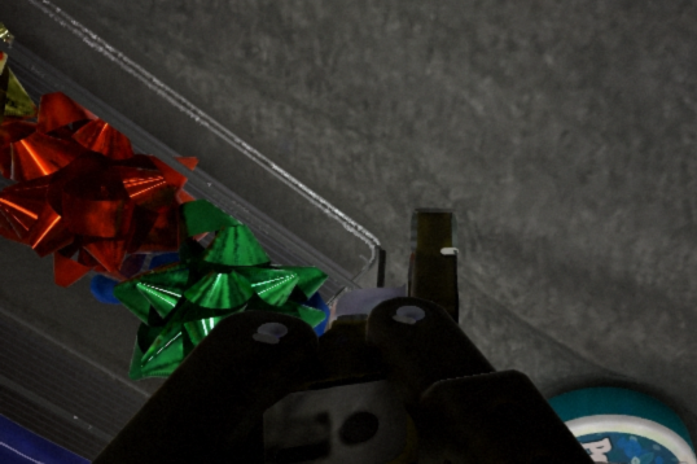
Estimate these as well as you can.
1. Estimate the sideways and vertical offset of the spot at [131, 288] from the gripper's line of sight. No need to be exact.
In its own frame, the gripper should go toward the spot at [131, 288] by 12 centimetres left and 5 centimetres down.
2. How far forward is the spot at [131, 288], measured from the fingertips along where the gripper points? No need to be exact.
The remaining forward travel before the fingers are even with the spot at [131, 288] is 9 centimetres.
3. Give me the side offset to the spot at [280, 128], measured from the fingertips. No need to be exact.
Measured left/right from the fingertips, the spot at [280, 128] sits 8 centimetres left.
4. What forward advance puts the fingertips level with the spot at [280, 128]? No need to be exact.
Looking down the gripper's axis, the fingertips are behind the spot at [280, 128] by 13 centimetres.
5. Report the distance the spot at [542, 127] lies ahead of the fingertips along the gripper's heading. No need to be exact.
Counting only the direction the gripper points, the spot at [542, 127] is ahead of the jaw tips by 13 centimetres.
